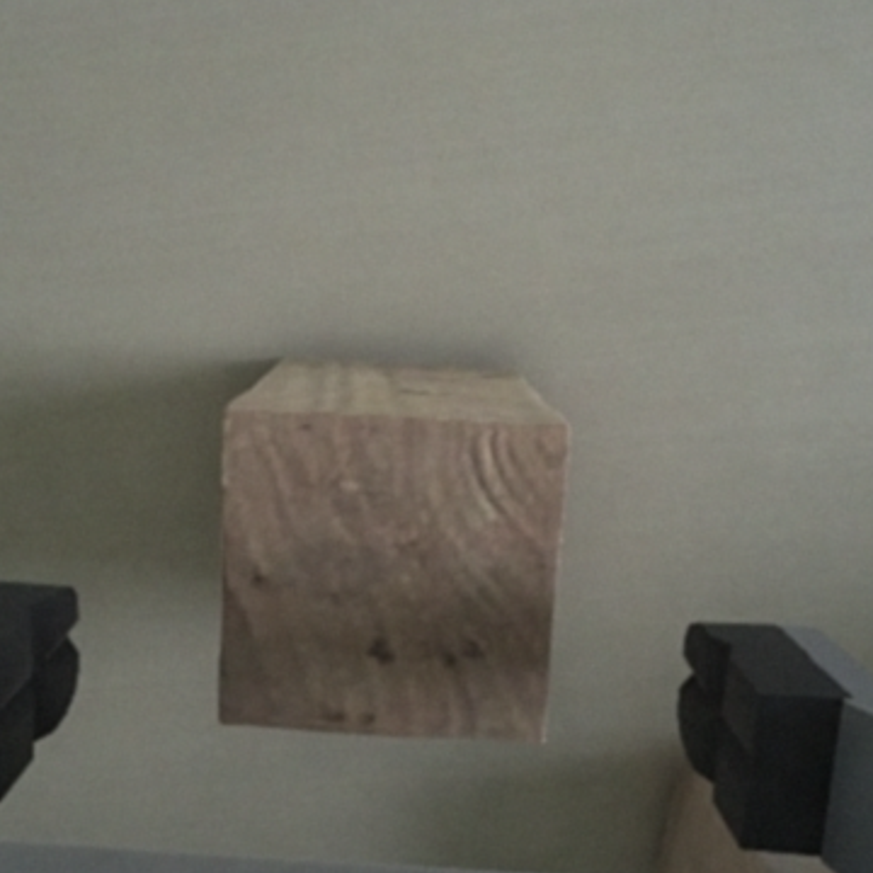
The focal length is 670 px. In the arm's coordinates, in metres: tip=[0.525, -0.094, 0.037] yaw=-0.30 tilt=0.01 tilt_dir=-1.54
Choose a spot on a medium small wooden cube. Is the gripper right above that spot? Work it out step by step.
Medium small wooden cube: at (432, 597)
Spot straight below the gripper: (380, 607)
Gap right in the picture ≈ 0.008 m
Gap up in the picture ≈ 0.002 m
Picture right, in the arm's axes = (cos(yaw), sin(yaw)) = (cos(-0.30), sin(-0.30)) = (0.955, -0.296)
Picture up, in the arm's axes = (-sin(yaw), cos(yaw)) = (0.296, 0.955)
Move = gap right × picture right + gap up × picture up = 0.008 × (0.955, -0.296) + 0.002 × (0.296, 0.955) = (0.008, 0.000) m
New position = tip + move = (0.525, -0.094) + (0.008, 0.000) = (0.533, -0.094) m
Length of the move = √(0.008² + 0.000²) = 0.008 m
Lined up (within 0.02 m)? 0.008 < 0.02, so yes
